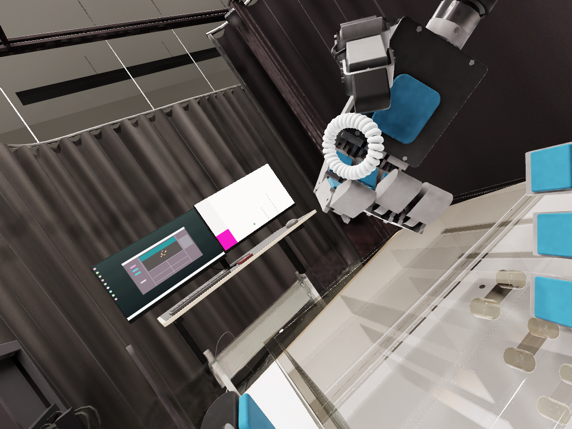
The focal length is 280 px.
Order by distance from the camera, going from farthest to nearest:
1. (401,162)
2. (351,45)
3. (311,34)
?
(311,34) > (401,162) > (351,45)

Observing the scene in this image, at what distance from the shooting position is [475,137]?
4.257ft

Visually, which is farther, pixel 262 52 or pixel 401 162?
pixel 262 52

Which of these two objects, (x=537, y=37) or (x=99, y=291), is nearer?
(x=537, y=37)

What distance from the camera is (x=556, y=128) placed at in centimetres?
107.0

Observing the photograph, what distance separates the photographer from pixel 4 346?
121.3 cm

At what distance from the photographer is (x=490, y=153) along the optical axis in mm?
1279

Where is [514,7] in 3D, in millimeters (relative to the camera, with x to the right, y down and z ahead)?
(830, -753, 1024)

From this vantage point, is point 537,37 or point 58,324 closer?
point 537,37

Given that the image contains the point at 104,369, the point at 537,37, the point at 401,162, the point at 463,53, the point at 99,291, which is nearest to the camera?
the point at 463,53

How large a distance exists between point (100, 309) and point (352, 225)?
1.603 metres

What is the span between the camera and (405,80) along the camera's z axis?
0.909 feet

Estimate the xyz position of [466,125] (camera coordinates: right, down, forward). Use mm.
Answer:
(836, -412, 1302)

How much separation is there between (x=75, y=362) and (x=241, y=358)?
880 millimetres

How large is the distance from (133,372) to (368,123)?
174.3 cm

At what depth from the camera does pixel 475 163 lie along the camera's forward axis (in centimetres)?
135.1

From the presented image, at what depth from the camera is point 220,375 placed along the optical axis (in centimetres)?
150.4

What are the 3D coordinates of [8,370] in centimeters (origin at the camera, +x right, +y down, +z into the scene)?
(-121.8, 68.3, 123.7)

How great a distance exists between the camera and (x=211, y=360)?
4.930ft

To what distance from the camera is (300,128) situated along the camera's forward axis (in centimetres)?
193.2

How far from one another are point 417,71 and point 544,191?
0.591ft

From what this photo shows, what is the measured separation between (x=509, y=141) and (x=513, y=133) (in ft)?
0.123

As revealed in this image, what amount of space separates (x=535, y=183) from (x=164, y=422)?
1834 mm
